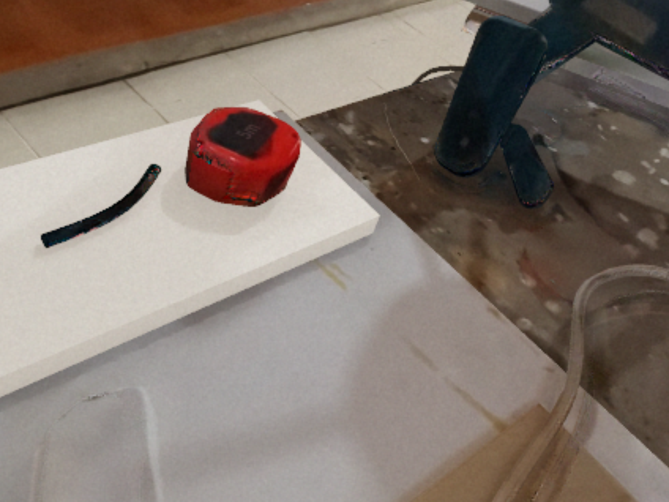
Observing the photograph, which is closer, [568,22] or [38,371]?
[38,371]

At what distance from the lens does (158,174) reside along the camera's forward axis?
45.0 cm

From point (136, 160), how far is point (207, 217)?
6.6 cm

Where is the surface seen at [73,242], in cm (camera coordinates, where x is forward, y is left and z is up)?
(40.0, 14.8, 0.5)

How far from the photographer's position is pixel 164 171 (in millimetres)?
461

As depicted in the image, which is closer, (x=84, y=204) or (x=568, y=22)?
(x=84, y=204)

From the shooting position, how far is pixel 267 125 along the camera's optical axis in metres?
0.463

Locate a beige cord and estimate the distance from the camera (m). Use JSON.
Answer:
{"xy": [510, 487], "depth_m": 0.355}

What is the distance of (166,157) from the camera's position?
47.1 cm

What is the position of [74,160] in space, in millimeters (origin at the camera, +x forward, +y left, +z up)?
(446, 164, 57)

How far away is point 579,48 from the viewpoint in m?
0.642

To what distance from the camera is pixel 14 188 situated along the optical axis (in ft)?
1.365

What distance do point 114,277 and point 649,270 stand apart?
14.79 inches

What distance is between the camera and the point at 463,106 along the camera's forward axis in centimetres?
57.5

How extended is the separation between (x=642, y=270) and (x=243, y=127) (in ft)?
0.992

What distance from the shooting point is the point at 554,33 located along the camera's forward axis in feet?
2.096

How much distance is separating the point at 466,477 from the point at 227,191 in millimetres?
215

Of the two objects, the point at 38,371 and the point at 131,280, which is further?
the point at 131,280
